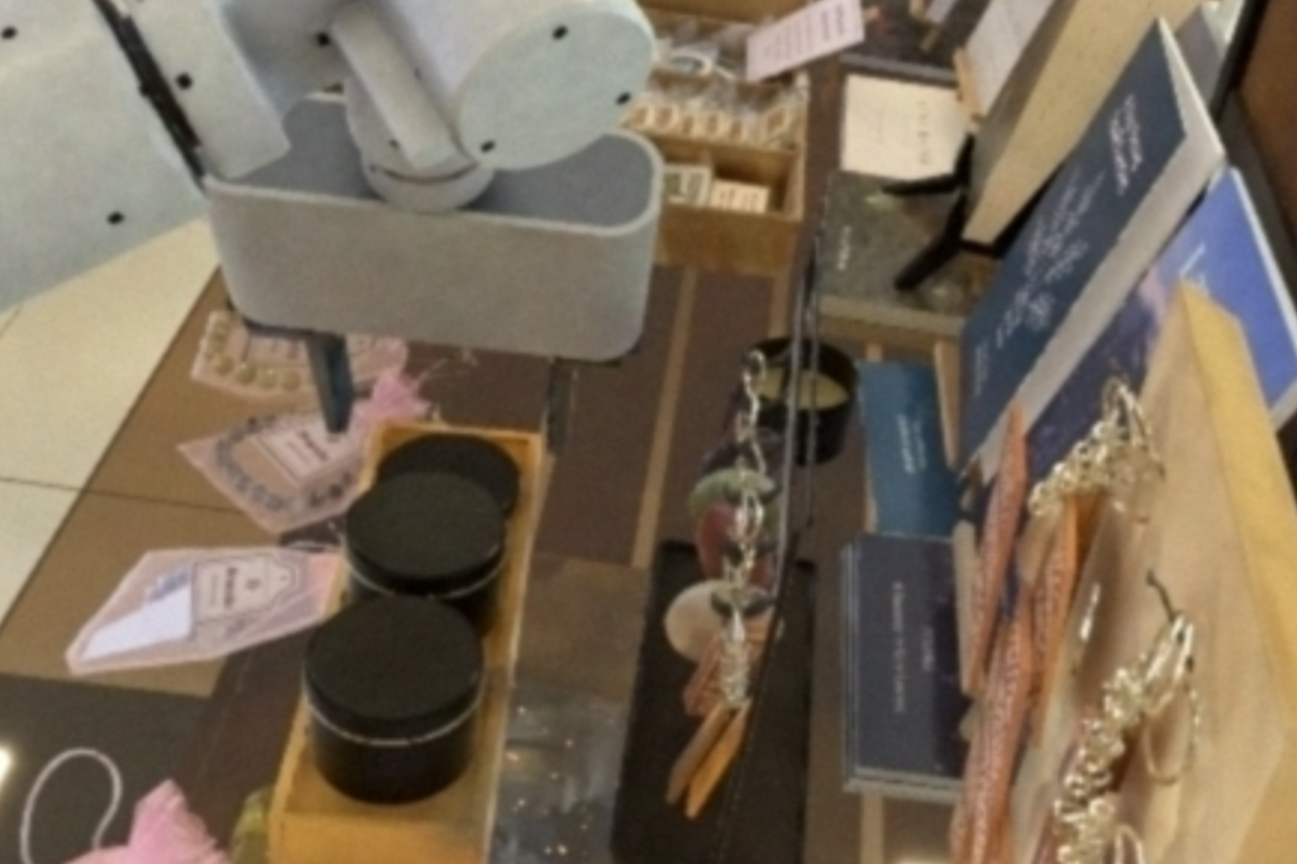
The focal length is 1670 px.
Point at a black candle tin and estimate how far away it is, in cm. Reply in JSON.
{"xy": [392, 772], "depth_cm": 60.9}
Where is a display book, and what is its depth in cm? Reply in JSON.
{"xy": [1041, 109], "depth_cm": 90.5}
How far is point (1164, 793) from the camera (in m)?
0.473
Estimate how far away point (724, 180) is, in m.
1.086
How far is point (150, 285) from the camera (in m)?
2.344
